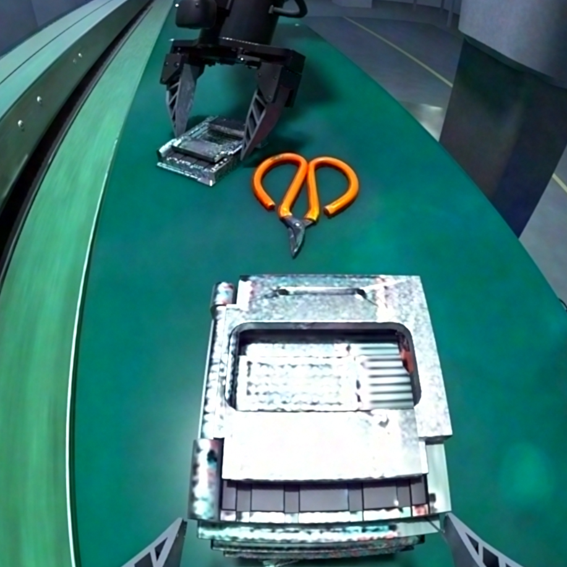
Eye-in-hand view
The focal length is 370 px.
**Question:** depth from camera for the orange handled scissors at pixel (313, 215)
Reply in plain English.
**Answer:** Looking through the camera, the orange handled scissors at pixel (313, 215) is about 275 mm away.

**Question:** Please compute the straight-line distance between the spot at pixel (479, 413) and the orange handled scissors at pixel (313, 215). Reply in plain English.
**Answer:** The orange handled scissors at pixel (313, 215) lies at a distance from the spot at pixel (479, 413) of about 179 mm.

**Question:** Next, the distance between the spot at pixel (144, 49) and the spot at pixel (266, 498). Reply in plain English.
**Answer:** The estimated distance from the spot at pixel (266, 498) to the spot at pixel (144, 49) is 855 mm.

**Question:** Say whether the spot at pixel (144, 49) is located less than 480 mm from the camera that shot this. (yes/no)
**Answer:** no

